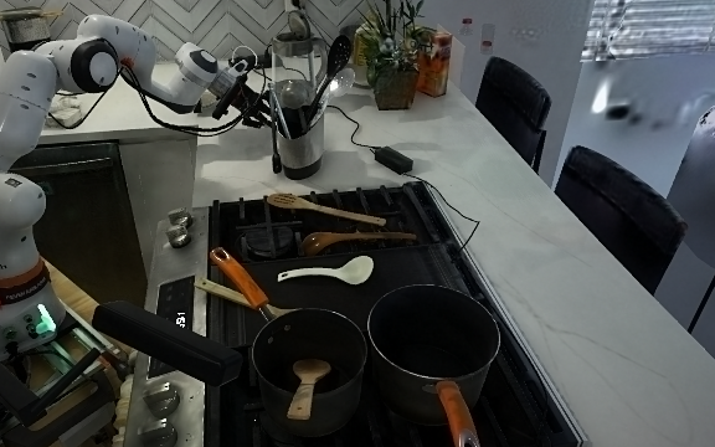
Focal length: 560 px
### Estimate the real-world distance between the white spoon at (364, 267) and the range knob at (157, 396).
18.2 in.

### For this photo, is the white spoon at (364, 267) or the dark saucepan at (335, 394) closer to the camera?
The dark saucepan.

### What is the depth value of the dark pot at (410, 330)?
38.0 in.

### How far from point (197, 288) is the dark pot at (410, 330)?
17.5 in.

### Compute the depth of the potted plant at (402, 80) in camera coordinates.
71.7 in.

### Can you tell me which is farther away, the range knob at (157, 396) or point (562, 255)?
Point (562, 255).

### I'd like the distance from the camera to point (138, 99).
76.0 in.

